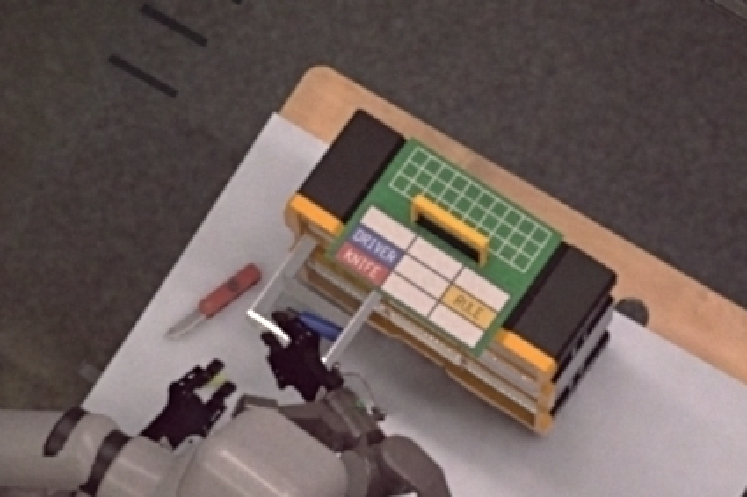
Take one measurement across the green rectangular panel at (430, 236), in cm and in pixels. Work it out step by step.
Real span: about 23.0 cm
Endpoints: (367, 195), (521, 296)
Span in pixels = sqrt((521 - 367)^2 + (296 - 195)^2) = 184 px
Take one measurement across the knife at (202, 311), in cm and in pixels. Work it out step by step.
Real span: about 14.7 cm
Endpoints: (169, 336), (258, 269)
Span in pixels = sqrt((258 - 169)^2 + (336 - 269)^2) = 111 px
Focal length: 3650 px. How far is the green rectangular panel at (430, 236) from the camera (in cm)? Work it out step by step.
Distance from the camera = focal length * real span / span in pixels = 3650 * 23.0 / 184 = 456.2 cm
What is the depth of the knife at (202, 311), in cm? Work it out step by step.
Distance from the camera = focal length * real span / span in pixels = 3650 * 14.7 / 111 = 483.4 cm
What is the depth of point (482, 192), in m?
4.522
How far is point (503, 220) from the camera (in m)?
4.512
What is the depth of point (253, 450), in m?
3.925
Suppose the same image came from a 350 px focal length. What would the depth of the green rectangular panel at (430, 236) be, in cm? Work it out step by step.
Distance from the camera = focal length * real span / span in pixels = 350 * 23.0 / 184 = 43.8 cm
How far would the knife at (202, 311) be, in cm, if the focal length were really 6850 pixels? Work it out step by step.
Distance from the camera = focal length * real span / span in pixels = 6850 * 14.7 / 111 = 907.2 cm
